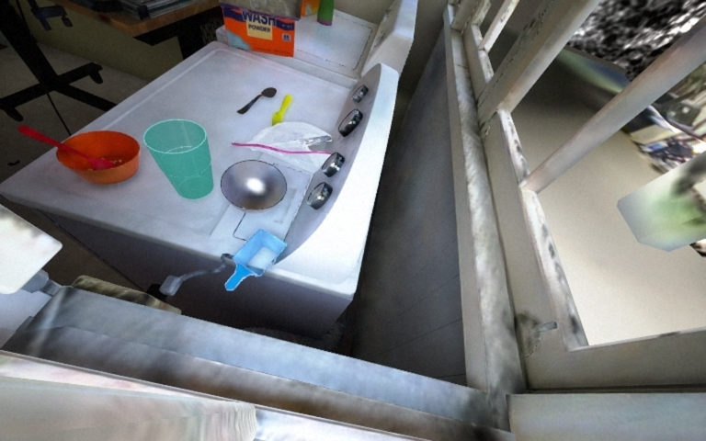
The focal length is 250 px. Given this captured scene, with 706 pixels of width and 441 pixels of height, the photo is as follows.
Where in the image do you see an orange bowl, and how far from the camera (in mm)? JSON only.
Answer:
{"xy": [129, 154], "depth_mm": 532}

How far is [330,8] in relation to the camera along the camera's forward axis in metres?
1.14

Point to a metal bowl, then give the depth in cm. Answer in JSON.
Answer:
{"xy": [251, 184], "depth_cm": 55.4}

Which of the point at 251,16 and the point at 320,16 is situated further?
the point at 320,16

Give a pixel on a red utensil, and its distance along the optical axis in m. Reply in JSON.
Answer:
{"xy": [23, 129], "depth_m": 0.432}

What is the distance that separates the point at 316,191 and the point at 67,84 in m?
2.22

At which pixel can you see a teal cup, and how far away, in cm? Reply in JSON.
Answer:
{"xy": [168, 142], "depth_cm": 46.6}

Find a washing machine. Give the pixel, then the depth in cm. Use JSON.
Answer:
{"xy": [346, 47], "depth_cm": 109.9}

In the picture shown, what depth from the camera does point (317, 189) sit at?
1.522 feet

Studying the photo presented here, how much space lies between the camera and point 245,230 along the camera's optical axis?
0.51 m

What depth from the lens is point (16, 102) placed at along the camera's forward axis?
141.8 cm

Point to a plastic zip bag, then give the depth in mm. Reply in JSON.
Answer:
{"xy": [280, 142], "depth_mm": 609}

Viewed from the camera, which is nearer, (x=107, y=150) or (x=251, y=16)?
(x=107, y=150)

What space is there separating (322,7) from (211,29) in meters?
0.84

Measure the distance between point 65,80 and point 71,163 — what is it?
1.88 m

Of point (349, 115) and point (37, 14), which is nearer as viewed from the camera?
point (349, 115)

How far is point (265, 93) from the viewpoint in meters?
0.77

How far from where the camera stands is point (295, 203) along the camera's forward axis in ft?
1.88

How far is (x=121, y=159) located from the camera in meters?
0.53

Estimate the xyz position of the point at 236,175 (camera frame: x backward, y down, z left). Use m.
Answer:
(-0.527, -0.094, 0.244)

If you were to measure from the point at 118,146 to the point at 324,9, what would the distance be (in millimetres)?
1069

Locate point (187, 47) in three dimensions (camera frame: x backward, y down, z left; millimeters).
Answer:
(-1081, -747, 711)

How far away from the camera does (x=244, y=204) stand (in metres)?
0.54
